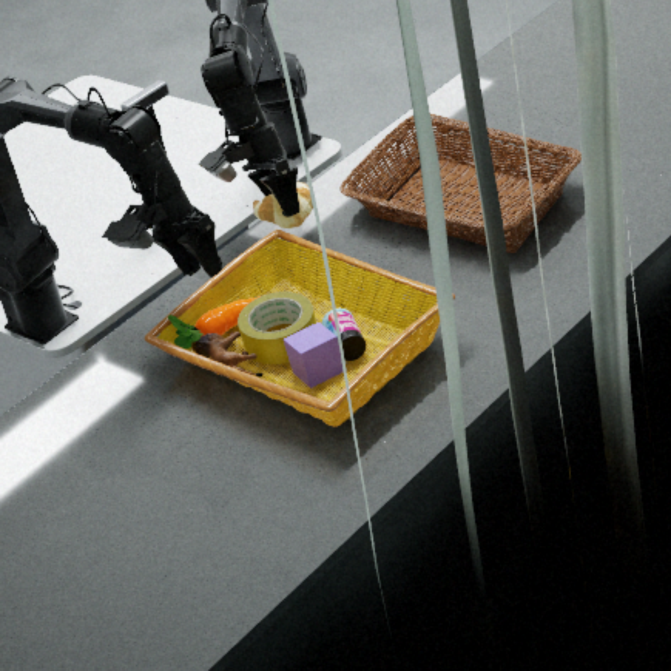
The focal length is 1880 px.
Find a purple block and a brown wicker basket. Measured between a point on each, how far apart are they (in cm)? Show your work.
Purple block: at (306, 350), depth ≈ 254.5 cm
Brown wicker basket: at (412, 213), depth ≈ 278.7 cm
Difference in the image plane ≈ 24.3 cm
Depth difference = 278.7 − 254.5 = 24.2 cm
Total distance = √(difference in the image plane² + depth difference²) = √(24.3² + 24.2²) = 34.3 cm
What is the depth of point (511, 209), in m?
2.839
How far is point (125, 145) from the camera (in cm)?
253.7
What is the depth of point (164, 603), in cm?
229.3
